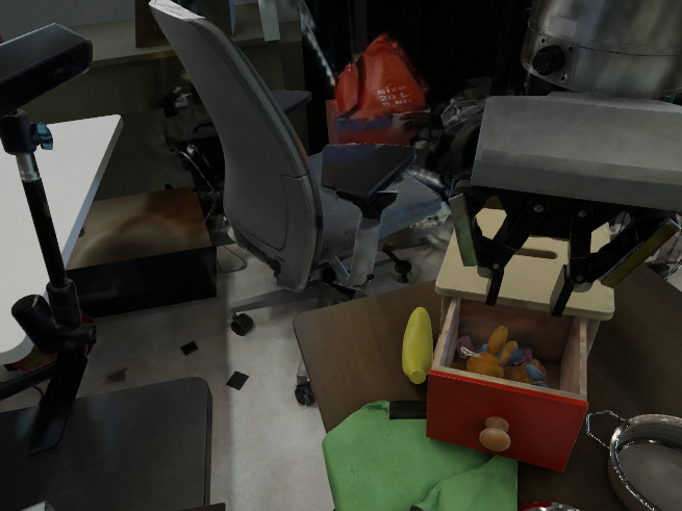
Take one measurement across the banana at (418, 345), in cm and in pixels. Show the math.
True size ≈ 3.2 cm
Endpoints: (402, 345), (433, 345)
Size in the image = 433 - 402 = 31 px
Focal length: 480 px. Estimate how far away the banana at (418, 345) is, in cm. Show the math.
Distance = focal length * true size / size in the image = 480 * 3.2 / 31 = 49.5 cm
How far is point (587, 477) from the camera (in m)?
0.41
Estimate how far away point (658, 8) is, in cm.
20.0
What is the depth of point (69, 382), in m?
0.51
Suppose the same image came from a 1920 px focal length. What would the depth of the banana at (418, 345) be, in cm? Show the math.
Distance = focal length * true size / size in the image = 1920 * 3.2 / 31 = 198.2 cm
